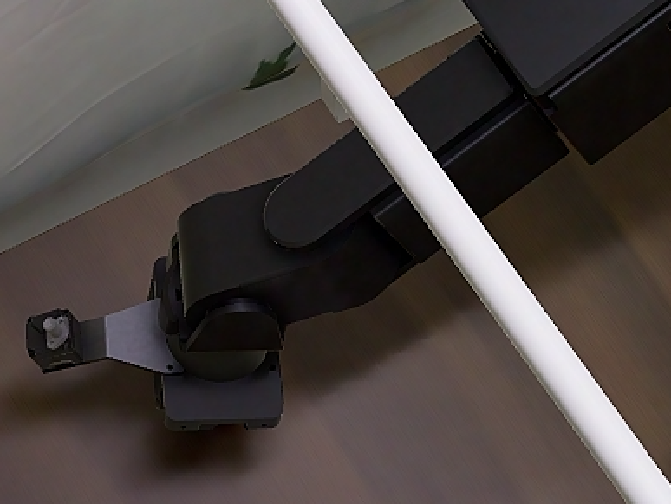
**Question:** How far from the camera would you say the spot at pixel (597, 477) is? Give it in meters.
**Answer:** 2.16 metres

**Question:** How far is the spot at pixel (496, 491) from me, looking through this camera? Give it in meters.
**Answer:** 2.15 metres

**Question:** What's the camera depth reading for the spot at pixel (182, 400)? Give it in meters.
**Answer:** 2.05 metres

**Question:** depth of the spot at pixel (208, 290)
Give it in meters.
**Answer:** 1.97 metres

